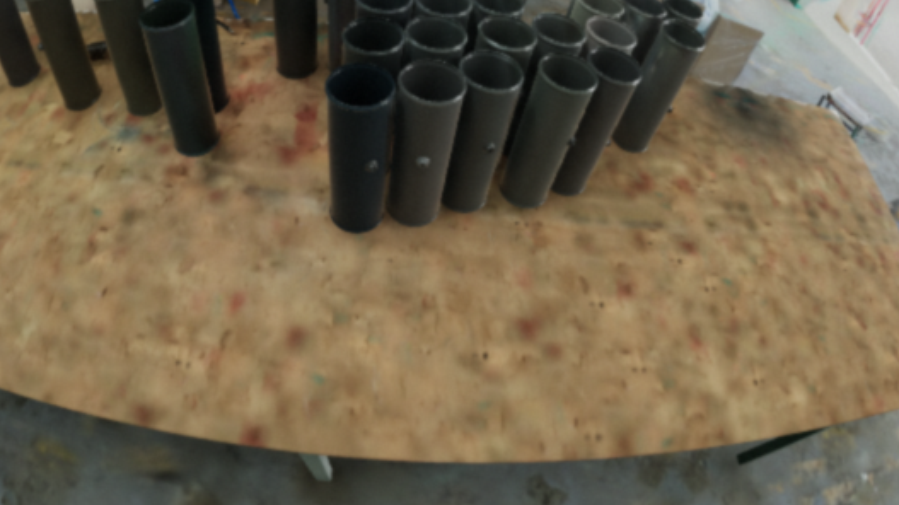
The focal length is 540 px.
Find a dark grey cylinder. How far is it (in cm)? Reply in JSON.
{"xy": [570, 94], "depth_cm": 72.6}
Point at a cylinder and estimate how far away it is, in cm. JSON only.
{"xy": [183, 79], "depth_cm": 74.6}
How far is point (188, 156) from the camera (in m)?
0.86
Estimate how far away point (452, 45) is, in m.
0.80
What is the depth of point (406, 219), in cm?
84.9
